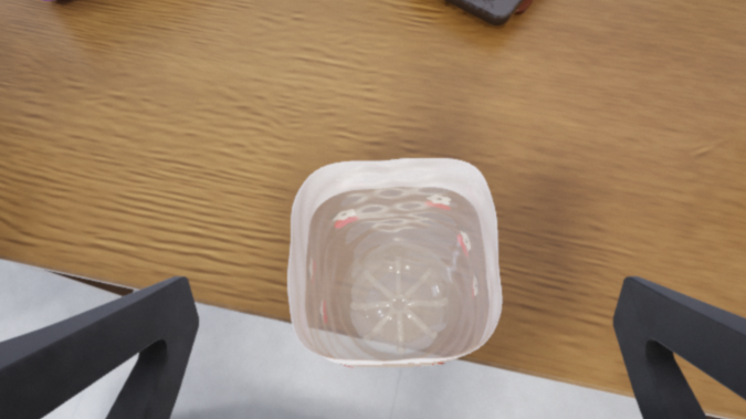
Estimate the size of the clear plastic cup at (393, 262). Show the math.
Real span ≈ 6.8 cm
Edge pixels: (288, 262), (498, 262)
Span in the image = 498 − 288 = 210 px
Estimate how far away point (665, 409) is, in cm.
9.1
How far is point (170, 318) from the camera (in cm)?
9.9
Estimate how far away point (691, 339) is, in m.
0.08
